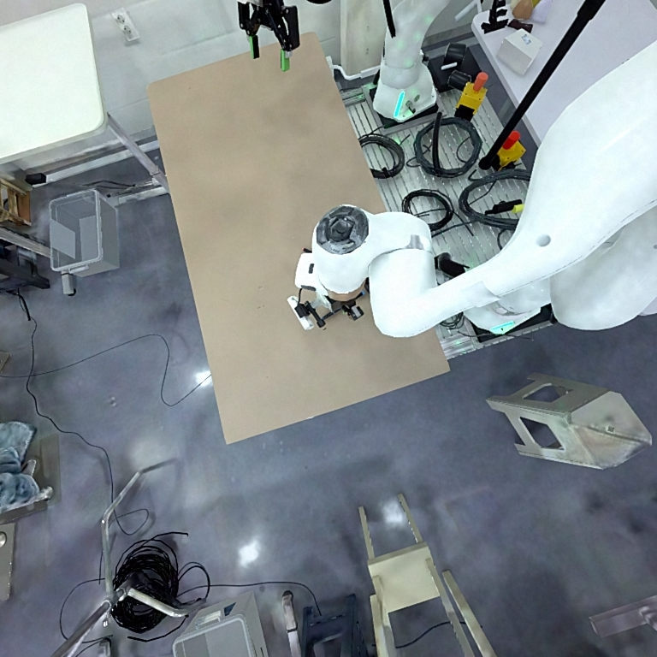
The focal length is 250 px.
### Is the box at (102, 218) or is the pale wooden furniture at (395, 588) the farther one from the camera? Reply in plain English.
Between the pale wooden furniture at (395, 588) and the box at (102, 218), the one that lies farther from the camera is the box.

### Please report the distance between the lens and the small white carton at (521, 47). A rough figure will do. Reply in plain English.
Along the camera's viewing axis, the small white carton at (521, 47) is 84cm out.

### What is the direct line distance between the small white carton at (521, 47) and the box at (102, 218)? A rough figure will do. Reply in plain English.
The 3D distance between the small white carton at (521, 47) and the box at (102, 218) comes to 229cm.

